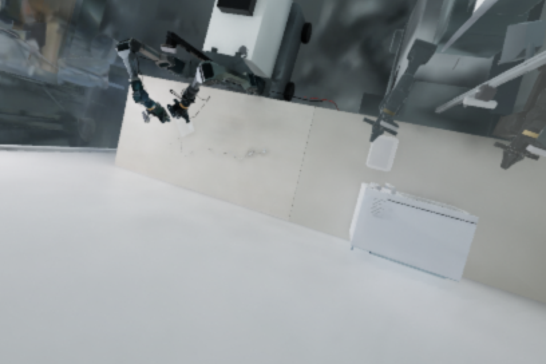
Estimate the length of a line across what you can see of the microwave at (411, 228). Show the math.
True span: about 30.5 cm
Edge pixels: (401, 263), (421, 198)
Apparent span = sqrt((421 - 401)^2 + (263 - 198)^2) = 68 px
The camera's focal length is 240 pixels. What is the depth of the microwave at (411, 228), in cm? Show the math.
Depth = focal length * true span / apparent span = 240 * 30.5 / 68 = 107.6 cm
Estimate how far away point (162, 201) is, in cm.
129.0
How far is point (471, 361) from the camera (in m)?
0.630
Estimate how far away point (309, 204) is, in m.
1.406
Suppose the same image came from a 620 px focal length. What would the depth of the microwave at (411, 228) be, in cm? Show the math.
Depth = focal length * true span / apparent span = 620 * 30.5 / 68 = 278.1 cm
